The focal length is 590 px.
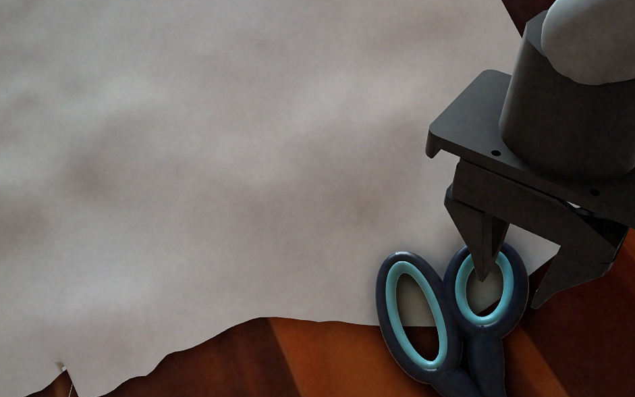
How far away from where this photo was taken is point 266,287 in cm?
39.2

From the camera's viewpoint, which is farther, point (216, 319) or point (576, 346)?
point (216, 319)

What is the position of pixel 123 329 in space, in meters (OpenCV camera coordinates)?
(-0.134, 0.091, 0.410)

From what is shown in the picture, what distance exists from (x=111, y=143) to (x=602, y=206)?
37.5cm

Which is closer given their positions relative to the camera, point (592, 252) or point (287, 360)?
point (592, 252)

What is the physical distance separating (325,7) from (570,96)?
29.7cm

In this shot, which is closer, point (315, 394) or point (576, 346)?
point (576, 346)

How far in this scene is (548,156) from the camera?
9.08 inches

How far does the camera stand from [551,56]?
8.19 inches

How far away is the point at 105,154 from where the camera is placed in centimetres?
47.5

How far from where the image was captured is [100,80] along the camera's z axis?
1.687 ft

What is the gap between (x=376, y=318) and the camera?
36.2cm

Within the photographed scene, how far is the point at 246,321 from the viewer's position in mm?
390

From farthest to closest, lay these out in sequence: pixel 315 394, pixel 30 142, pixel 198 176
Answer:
pixel 30 142 → pixel 198 176 → pixel 315 394

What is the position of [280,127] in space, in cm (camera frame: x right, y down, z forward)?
(-2.7, -5.2, 43.7)

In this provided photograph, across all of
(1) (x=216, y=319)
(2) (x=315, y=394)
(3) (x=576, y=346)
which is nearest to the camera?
(3) (x=576, y=346)

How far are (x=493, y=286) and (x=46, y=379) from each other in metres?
0.31

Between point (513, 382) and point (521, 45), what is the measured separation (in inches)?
7.42

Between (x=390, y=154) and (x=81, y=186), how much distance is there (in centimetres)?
25.1

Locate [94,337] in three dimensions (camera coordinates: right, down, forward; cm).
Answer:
(-15.5, 9.7, 41.4)

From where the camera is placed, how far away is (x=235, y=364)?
0.38 metres

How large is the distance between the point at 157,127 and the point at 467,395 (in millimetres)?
304

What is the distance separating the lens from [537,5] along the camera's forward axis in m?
0.42
